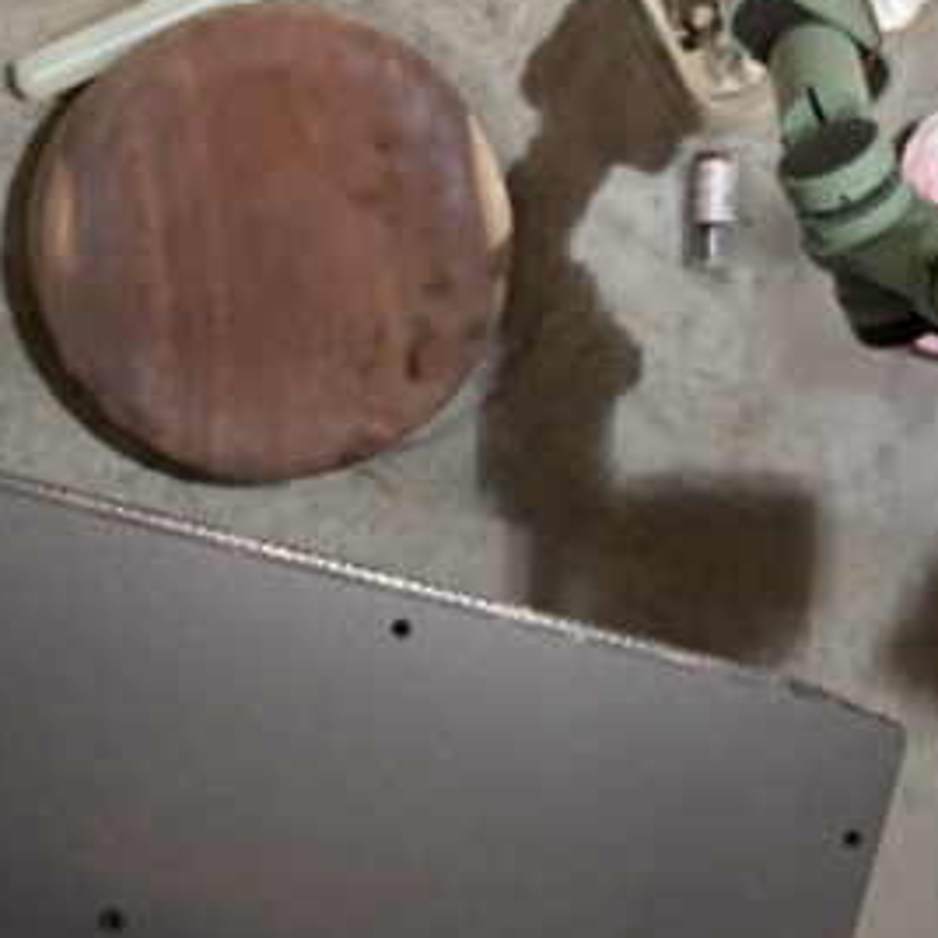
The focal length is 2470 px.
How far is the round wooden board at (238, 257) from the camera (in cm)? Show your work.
True size: about 28.4 cm
Endpoints: (56, 348), (486, 134)
Apparent size = sqrt((486 - 56)^2 + (348 - 134)^2) = 480 px
Distance = focal length * true size / apparent size = 2470 * 28.4 / 480 = 146.1 cm
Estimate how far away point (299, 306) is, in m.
1.457
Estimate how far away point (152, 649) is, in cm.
113.1
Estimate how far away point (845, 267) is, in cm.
118.3
